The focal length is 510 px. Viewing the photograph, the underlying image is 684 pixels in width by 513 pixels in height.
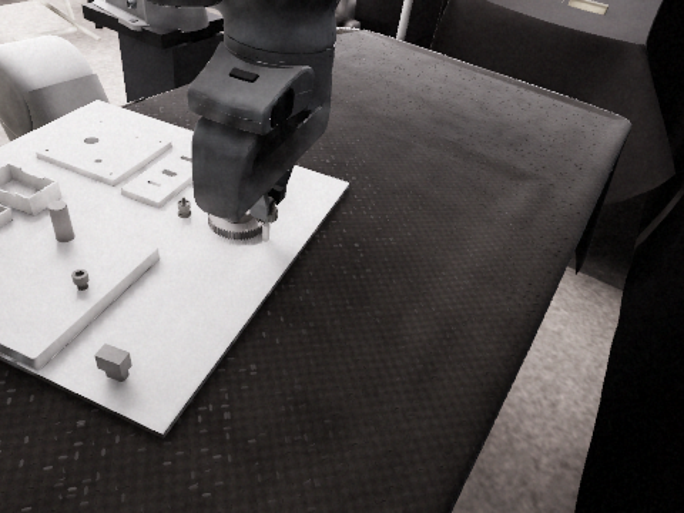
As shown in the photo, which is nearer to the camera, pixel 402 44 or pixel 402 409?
pixel 402 409

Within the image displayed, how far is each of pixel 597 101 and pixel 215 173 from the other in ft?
5.142

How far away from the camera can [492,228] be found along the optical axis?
24.47 inches

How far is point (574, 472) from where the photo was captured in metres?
1.280

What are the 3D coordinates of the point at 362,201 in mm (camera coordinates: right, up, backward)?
(25, 67, -628)

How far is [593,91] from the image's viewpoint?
1596 millimetres

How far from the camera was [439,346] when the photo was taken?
1.519ft

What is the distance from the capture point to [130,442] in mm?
355

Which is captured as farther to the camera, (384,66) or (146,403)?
(384,66)

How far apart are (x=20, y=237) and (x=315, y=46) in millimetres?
337

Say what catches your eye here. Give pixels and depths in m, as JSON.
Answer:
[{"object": "grey small block", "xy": [107, 362], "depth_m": 0.366}]

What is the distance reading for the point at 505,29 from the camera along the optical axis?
162.5cm

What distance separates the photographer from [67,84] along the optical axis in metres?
0.783

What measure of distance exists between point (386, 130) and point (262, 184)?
40.7 centimetres

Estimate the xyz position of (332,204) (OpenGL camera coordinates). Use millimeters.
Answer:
(-11, 61, -601)

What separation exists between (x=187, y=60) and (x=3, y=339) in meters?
0.721

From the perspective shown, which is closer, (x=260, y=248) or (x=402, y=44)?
(x=260, y=248)

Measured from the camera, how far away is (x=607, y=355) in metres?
1.602
